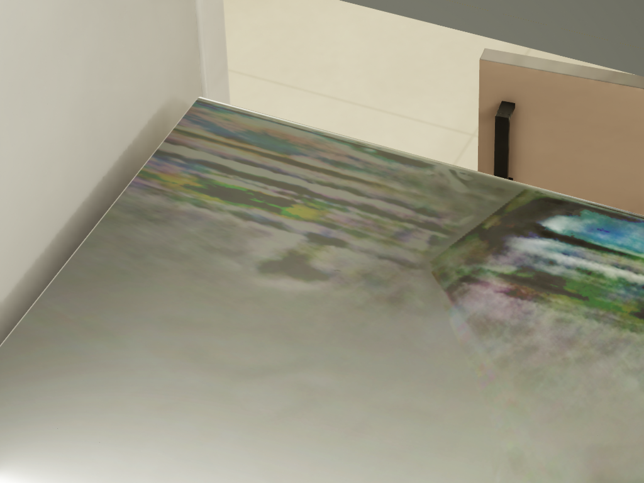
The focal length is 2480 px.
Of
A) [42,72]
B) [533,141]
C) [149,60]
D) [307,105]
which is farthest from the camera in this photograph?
[307,105]

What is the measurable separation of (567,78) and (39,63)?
1.816 ft

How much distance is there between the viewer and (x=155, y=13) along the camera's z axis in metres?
2.240

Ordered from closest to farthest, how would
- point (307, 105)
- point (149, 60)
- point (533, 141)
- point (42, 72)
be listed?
point (42, 72)
point (149, 60)
point (533, 141)
point (307, 105)

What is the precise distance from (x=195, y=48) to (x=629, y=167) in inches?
17.16

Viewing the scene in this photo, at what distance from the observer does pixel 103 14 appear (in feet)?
7.031

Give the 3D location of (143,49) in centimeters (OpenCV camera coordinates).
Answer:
(-16.1, -17.3, 223.7)

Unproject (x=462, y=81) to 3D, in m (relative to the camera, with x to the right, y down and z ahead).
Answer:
(0.207, -0.236, 3.652)

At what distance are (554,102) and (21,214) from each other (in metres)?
0.564

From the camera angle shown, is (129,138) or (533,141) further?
(533,141)

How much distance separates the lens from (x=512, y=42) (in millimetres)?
1328

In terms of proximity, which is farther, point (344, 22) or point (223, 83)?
point (344, 22)

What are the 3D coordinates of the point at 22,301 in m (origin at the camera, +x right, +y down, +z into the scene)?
(-0.259, 0.052, 2.145)

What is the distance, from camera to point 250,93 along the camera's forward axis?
3.645m

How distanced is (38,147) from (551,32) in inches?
33.99

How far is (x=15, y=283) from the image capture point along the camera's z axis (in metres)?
2.124

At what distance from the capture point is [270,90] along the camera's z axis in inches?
143.67

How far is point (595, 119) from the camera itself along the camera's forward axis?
237.6 cm

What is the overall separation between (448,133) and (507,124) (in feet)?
3.873

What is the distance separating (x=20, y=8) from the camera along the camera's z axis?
2.001 meters

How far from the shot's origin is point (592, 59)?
1.312 meters

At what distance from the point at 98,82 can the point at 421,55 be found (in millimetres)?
1577

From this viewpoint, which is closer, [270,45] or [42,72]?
[42,72]
